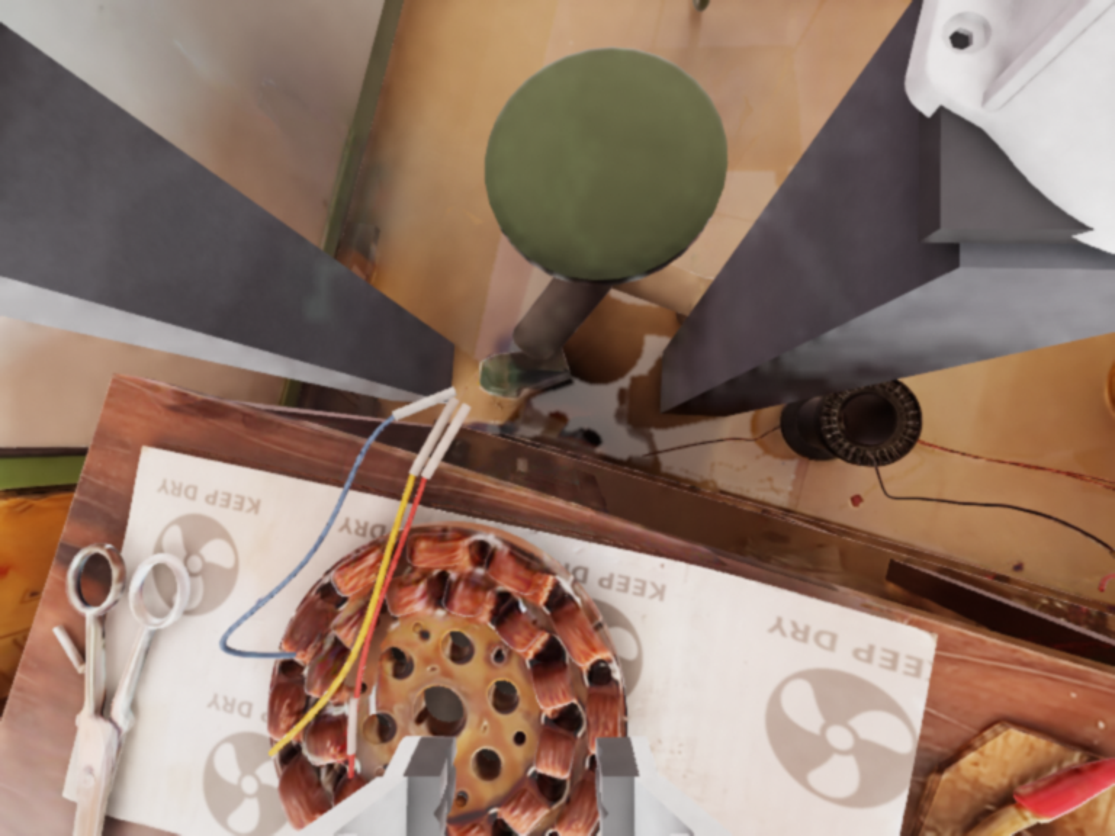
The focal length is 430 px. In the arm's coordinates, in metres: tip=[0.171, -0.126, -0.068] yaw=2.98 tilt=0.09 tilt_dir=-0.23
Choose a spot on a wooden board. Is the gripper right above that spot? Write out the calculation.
Wooden board: pixel (1005, 751)
Going straight down, the gripper lands at: (538, 704)
Gap right in the image ≈ 0.164 m
Gap up in the image ≈ -0.015 m
Image right, in the arm's axes = (cos(yaw), sin(yaw)) = (cos(2.98), sin(2.98)) = (-0.987, 0.161)
Image up, in the arm's axes = (-sin(yaw), cos(yaw)) = (-0.161, -0.987)
Move = gap right × image right + gap up × image up = 0.164 × (-0.987, 0.161) + (-0.015) × (-0.161, -0.987) = (-0.159, 0.041) m
New position = tip + move = (0.171, -0.126) + (-0.159, 0.041) = (0.012, -0.085) m
Length of the move = √((-0.159)² + 0.041²) = 0.164 m
Lined up (within 0.02 m)? 0.164 ≥ 0.02, so no
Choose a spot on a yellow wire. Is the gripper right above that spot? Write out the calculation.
Yellow wire: pixel (433, 439)
Going straight down, the gripper lands at: (538, 704)
Gap right in the image ≈ -0.040 m
Gap up in the image ≈ 0.094 m
Image right, in the arm's axes = (cos(yaw), sin(yaw)) = (cos(2.98), sin(2.98)) = (-0.987, 0.161)
Image up, in the arm's axes = (-sin(yaw), cos(yaw)) = (-0.161, -0.987)
Move = gap right × image right + gap up × image up = -0.040 × (-0.987, 0.161) + 0.094 × (-0.161, -0.987) = (0.024, -0.099) m
New position = tip + move = (0.171, -0.126) + (0.024, -0.099) = (0.195, -0.225) m
Length of the move = √(0.024² + (-0.099)²) = 0.102 m
Lined up (within 0.02 m)? 0.102 ≥ 0.02, so no
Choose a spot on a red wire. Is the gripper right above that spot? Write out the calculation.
Red wire: pixel (440, 447)
Going straight down, the gripper lands at: (538, 704)
Gap right in the image ≈ -0.036 m
Gap up in the image ≈ 0.090 m
Image right, in the arm's axes = (cos(yaw), sin(yaw)) = (cos(2.98), sin(2.98)) = (-0.987, 0.161)
Image up, in the arm's axes = (-sin(yaw), cos(yaw)) = (-0.161, -0.987)
Move = gap right × image right + gap up × image up = -0.036 × (-0.987, 0.161) + 0.090 × (-0.161, -0.987) = (0.021, -0.095) m
New position = tip + move = (0.171, -0.126) + (0.021, -0.095) = (0.192, -0.221) m
Length of the move = √(0.021² + (-0.095)²) = 0.097 m
Lined up (within 0.02 m)? 0.097 ≥ 0.02, so no
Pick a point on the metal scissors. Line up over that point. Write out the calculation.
Metal scissors: pixel (105, 735)
Going straight down, the gripper lands at: (538, 704)
Gap right in the image ≈ -0.180 m
Gap up in the image ≈ -0.028 m
Image right, in the arm's axes = (cos(yaw), sin(yaw)) = (cos(2.98), sin(2.98)) = (-0.987, 0.161)
Image up, in the arm's axes = (-sin(yaw), cos(yaw)) = (-0.161, -0.987)
Move = gap right × image right + gap up × image up = -0.180 × (-0.987, 0.161) + (-0.028) × (-0.161, -0.987) = (0.182, -0.001) m
New position = tip + move = (0.171, -0.126) + (0.182, -0.001) = (0.353, -0.127) m
Length of the move = √(0.182² + (-0.001)²) = 0.182 m
Lined up before moving (within 0.02 m)? 0.182 ≥ 0.02, so no
